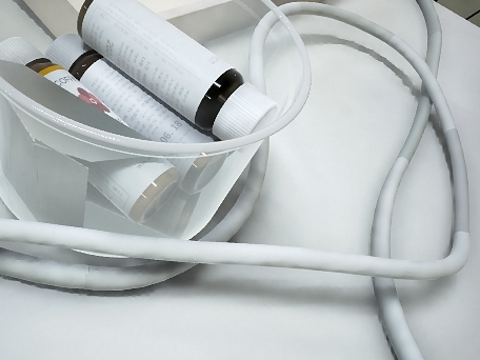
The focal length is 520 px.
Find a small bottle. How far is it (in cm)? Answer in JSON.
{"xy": [122, 19], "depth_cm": 18.0}
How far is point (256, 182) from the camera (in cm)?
21.0
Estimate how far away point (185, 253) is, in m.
0.174
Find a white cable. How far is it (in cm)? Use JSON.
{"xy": [399, 340], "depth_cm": 20.0}
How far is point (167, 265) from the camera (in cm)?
18.8
